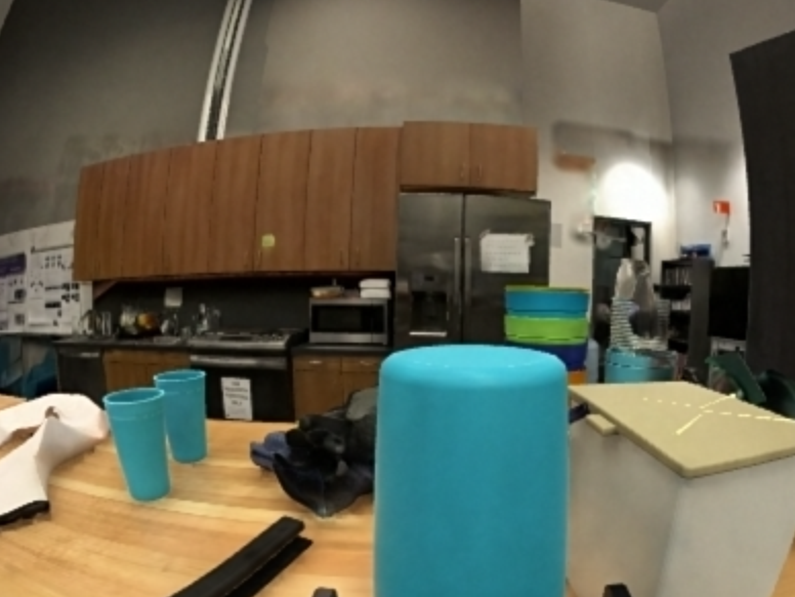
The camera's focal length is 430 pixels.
1. how far sideways is the crumpled dark fabric @ (304, 493) from the tool tip
A: 16 cm left
B: 16 cm right
A
2. For point (97, 571), what's the left/right correction for the gripper?
A: 31 cm left
B: 31 cm right
A
3. To get my fingers lined up with point (273, 532), which way and how far do I move sideways?
A: 16 cm left
B: 16 cm right
A
4. vertical offset, wrist-cam image, gripper line to point (97, 571)
A: 13 cm up
B: 13 cm down
B
